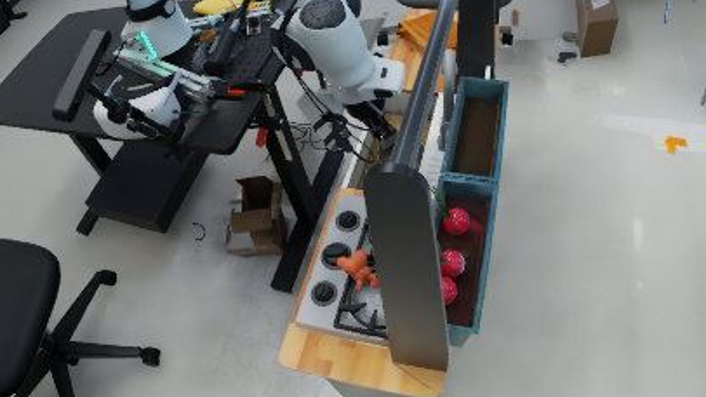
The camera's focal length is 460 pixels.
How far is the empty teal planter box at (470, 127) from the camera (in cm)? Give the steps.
True span ≈ 10.0 cm
Endpoints: (450, 125), (504, 132)
Span in the image = √((504 - 450)² + (132 - 125)²) = 54 px
Distance from the camera = focal length · true span / span in the image = 460 · 10.0 / 54 = 85.2 cm
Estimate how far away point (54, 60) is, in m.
1.213
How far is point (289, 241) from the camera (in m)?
1.522
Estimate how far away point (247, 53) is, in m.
1.043
